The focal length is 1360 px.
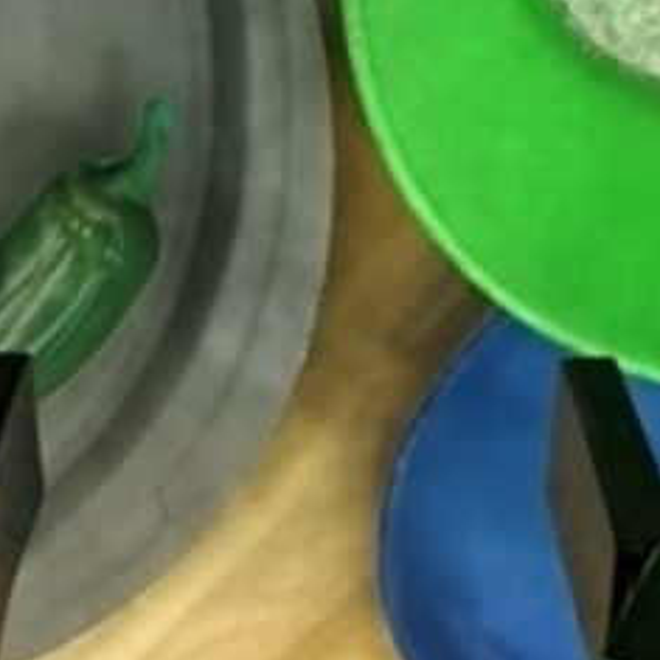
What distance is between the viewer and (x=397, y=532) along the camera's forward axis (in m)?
0.33

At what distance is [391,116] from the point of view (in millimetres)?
217

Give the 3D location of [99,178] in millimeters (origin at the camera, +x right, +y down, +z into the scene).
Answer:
(-44, -29, 260)

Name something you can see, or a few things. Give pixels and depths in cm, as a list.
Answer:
- green vegetable (9, 293): 26.4 cm

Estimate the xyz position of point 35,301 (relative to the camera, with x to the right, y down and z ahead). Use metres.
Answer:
(-0.057, -0.005, 0.263)

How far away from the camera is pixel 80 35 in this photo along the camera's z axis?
10.66 inches

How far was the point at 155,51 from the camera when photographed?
273 mm

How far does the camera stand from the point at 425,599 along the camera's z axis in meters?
0.34

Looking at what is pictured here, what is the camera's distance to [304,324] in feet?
0.97

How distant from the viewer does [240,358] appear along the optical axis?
0.988 feet

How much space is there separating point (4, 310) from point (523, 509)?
139 mm

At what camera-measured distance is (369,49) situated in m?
0.21
